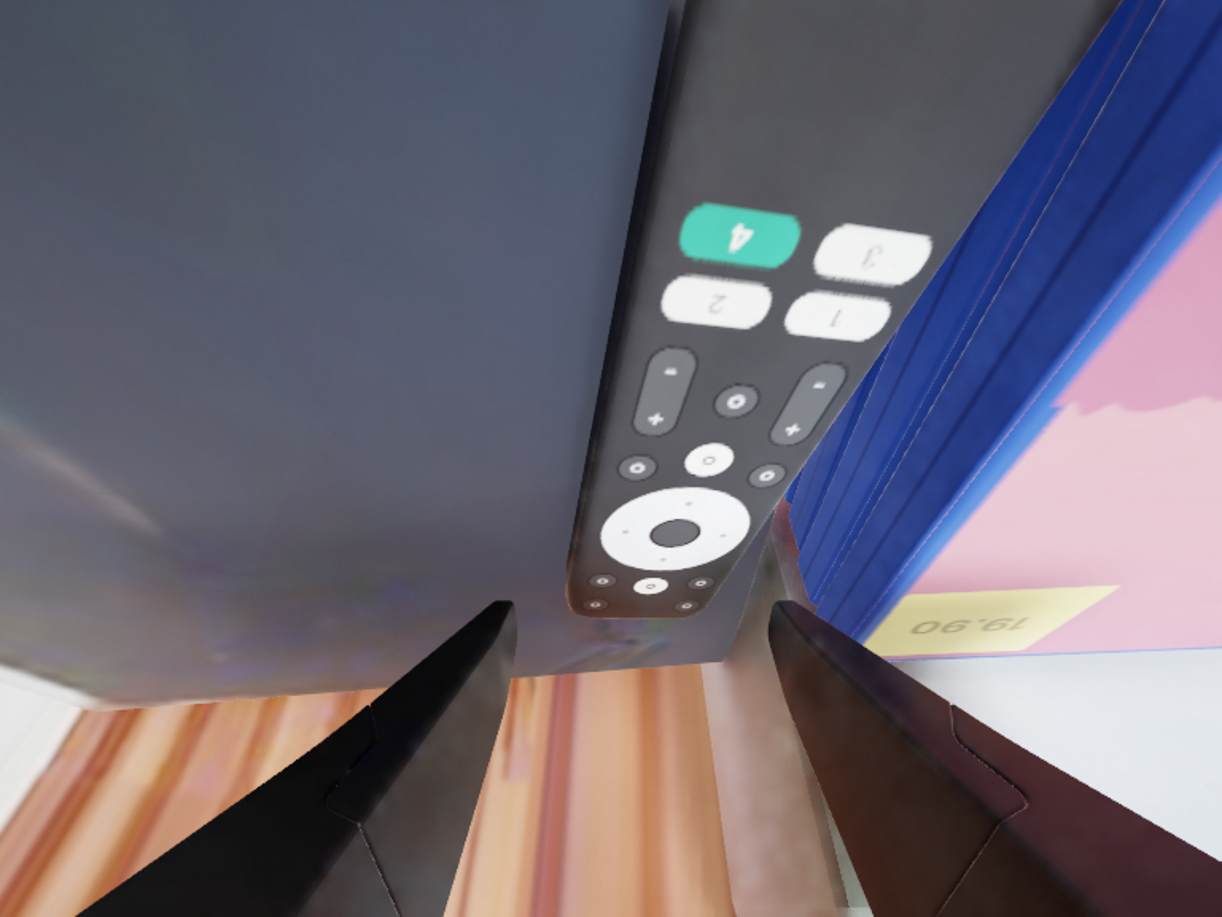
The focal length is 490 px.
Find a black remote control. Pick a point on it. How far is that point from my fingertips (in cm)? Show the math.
Where the fingertips would meet: at (643, 613), depth ≈ 10.4 cm
Black remote control: at (764, 206), depth ≈ 5.1 cm
Forward = object depth - fingertip depth = 5.1 - 10.4 = -5.3 cm
Right of the fingertips ≈ 0.9 cm
Down from the fingertips ≈ -5.9 cm
Total distance = √(forward² + right² + down²) = √((-5.3)² + 0.9² + (-5.9)²) = 8.0 cm
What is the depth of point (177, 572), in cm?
12.6
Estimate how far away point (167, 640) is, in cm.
15.6
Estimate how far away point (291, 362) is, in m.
0.080
